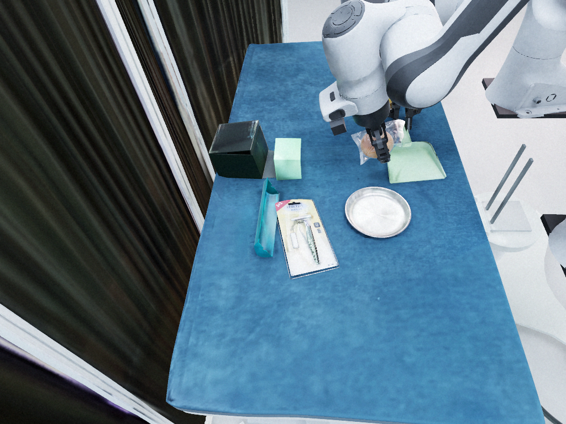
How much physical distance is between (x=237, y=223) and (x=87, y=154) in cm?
35.7

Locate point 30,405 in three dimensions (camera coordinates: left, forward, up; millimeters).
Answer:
(280, 399, -214)

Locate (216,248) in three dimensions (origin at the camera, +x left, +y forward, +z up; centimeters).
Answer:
(14.1, 76.3, -7.8)

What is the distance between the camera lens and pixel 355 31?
20.52 inches

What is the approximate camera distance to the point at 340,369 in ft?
1.957

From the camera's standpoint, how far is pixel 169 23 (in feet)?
3.622

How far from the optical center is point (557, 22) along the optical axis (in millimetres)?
790

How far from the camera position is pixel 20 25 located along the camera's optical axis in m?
0.392

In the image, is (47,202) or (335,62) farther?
(335,62)

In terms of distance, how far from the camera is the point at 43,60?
1.407 feet

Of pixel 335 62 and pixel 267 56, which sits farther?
pixel 267 56

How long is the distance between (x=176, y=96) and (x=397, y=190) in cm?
83.4

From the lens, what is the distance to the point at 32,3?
1.362 feet

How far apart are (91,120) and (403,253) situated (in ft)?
1.959

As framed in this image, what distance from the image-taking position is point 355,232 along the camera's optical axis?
762 mm

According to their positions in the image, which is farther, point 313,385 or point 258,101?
point 258,101

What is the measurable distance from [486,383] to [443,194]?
0.395 m

